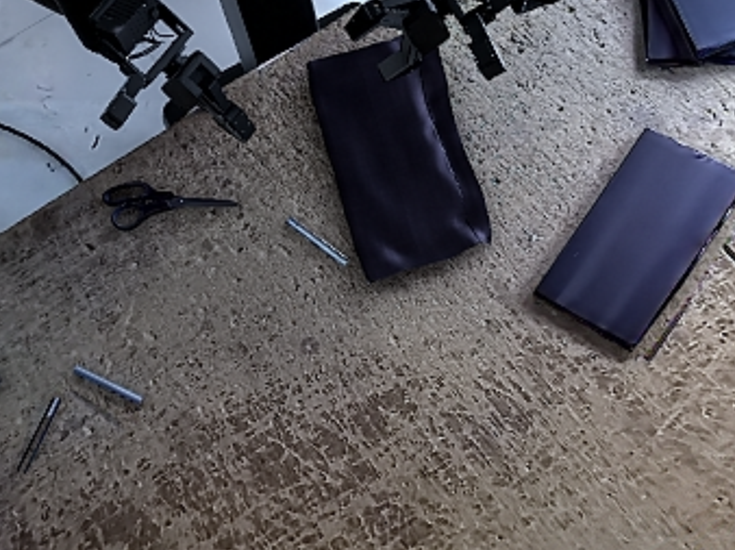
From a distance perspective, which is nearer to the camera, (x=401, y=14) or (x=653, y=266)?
(x=401, y=14)

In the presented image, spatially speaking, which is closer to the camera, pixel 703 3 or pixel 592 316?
pixel 592 316

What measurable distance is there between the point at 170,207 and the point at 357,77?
14.32 inches

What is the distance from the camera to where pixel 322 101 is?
1679mm

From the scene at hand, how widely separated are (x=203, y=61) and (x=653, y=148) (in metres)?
0.66

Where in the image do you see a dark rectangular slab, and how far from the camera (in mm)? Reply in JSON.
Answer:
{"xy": [620, 248], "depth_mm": 1498}

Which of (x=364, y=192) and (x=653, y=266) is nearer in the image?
(x=653, y=266)

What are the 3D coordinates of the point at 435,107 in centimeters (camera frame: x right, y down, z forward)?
(10.6, -26.0, 165.1)

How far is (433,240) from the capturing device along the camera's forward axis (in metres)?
1.54

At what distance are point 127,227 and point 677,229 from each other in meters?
0.82

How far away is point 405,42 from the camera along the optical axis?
55.88 inches

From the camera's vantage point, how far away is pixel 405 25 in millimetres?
1345

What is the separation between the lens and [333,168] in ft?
5.32

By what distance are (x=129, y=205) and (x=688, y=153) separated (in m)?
0.85

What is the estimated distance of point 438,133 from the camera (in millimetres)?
1629

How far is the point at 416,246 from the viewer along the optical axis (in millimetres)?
1541

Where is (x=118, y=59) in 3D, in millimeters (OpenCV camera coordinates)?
(-338, -292, 1432)

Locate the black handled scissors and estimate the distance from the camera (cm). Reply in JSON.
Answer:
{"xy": [164, 205], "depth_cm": 163.7}

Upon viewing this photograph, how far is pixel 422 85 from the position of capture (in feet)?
5.55
